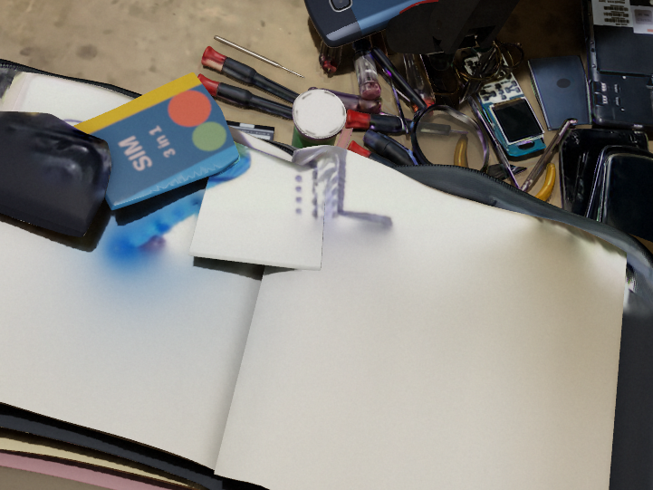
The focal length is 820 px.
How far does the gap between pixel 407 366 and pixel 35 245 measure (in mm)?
191

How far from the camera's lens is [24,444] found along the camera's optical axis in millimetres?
417

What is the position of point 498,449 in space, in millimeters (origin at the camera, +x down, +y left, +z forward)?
(94, -79, 376)

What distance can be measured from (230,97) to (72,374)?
30.2 centimetres

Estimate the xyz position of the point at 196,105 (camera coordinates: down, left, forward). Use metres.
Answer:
(-0.072, 0.067, 0.424)

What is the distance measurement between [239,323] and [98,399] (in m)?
0.076

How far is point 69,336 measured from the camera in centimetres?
39.8

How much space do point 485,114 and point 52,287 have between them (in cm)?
39.0

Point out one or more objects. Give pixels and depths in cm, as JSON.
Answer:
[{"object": "magnifying glass", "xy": [457, 135], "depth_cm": 64.0}, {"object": "colorful card", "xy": [179, 121], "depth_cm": 42.0}, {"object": "white paper", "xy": [269, 193], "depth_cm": 41.6}, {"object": "blue phone", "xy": [333, 14], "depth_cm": 61.2}, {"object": "opened black phone", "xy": [633, 46], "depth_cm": 68.1}]

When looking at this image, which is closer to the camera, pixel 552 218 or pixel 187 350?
pixel 187 350

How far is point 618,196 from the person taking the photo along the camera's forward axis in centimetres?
61.9

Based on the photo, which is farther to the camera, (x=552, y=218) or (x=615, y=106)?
(x=615, y=106)

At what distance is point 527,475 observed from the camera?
377 mm

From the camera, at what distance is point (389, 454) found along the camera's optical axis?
1.238 feet

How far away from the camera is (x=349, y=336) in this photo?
39.4 cm

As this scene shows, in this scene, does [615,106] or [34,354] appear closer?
[34,354]

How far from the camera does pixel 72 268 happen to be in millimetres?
408

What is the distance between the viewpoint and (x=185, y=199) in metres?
0.421
